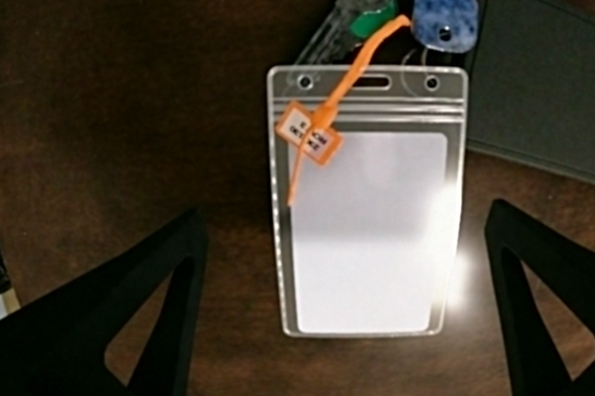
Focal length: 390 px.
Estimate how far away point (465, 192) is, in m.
0.141
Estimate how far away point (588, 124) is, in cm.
13.0
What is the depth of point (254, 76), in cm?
13.4
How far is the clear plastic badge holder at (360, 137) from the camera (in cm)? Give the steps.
True size ≈ 6.7 cm
Edges: (269, 137), (465, 137)
Apparent size = 465 - 269 = 196 px
Distance from the camera = focal length · true size / apparent size = 390 · 6.7 / 196 = 13.3 cm
